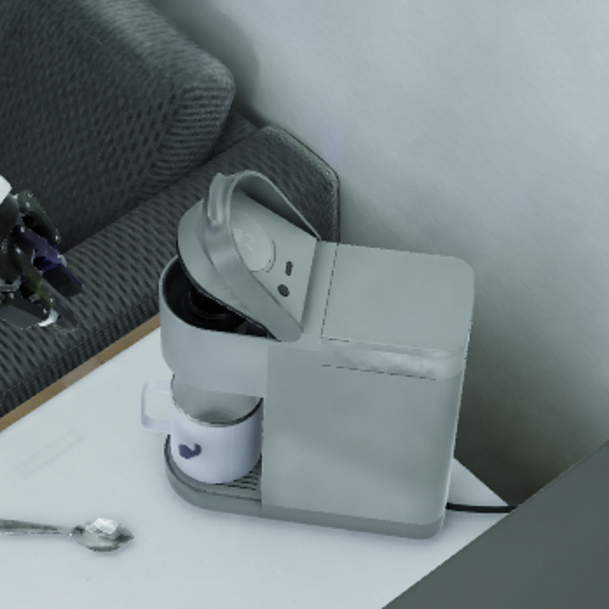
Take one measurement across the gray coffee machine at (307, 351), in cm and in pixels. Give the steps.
Physical size ~ 26.8 cm
Edge pixels: (160, 331), (464, 373)
Size in pixels = sqrt((464 - 160)**2 + (373 - 331)**2) = 307 px
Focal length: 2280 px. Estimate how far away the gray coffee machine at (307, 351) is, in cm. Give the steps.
Distance = focal length * physical size / size in pixels = 2280 * 26.8 / 307 = 199.0 cm
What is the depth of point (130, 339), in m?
2.401
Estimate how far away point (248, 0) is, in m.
2.531
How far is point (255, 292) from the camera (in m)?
1.933
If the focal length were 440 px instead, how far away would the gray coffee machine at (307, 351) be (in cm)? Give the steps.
Distance = focal length * physical size / size in pixels = 440 * 26.8 / 307 = 38.4 cm
